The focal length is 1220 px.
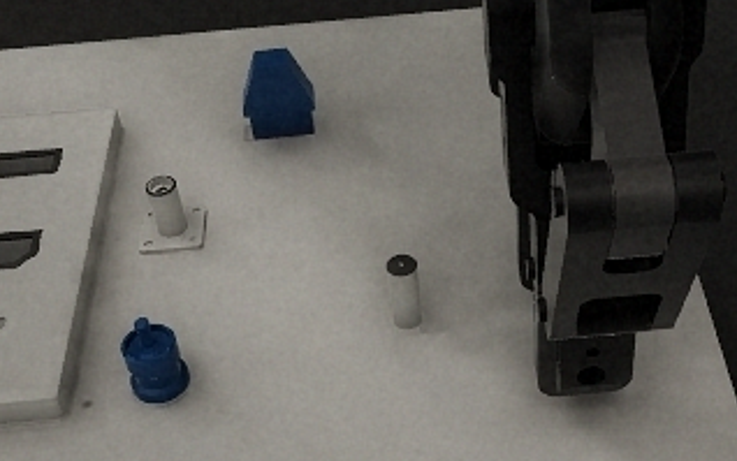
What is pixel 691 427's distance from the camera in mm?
277

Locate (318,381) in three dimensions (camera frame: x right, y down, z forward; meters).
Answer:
(-0.012, 0.037, 0.300)

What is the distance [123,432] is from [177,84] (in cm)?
14.3

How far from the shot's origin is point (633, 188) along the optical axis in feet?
0.610

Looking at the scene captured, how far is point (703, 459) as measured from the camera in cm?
27.0

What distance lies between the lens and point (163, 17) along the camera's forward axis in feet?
1.455

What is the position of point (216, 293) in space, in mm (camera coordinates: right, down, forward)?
(-40, 17, 327)

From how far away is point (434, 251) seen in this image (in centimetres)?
33.0

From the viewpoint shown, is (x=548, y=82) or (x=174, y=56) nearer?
(x=548, y=82)

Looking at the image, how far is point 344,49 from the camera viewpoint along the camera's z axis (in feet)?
1.334

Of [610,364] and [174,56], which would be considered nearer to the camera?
[610,364]

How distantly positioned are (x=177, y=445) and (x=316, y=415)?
0.033 m

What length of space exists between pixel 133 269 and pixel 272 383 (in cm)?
6.0

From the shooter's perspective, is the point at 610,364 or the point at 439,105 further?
the point at 439,105

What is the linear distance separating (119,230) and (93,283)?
2.2cm

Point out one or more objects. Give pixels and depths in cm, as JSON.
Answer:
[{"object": "small blue cylinder", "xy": [142, 353], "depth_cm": 29.5}, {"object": "small blue block", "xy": [272, 91], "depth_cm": 36.2}]

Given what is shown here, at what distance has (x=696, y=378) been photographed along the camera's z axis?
0.945 feet

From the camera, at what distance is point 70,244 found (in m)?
0.334
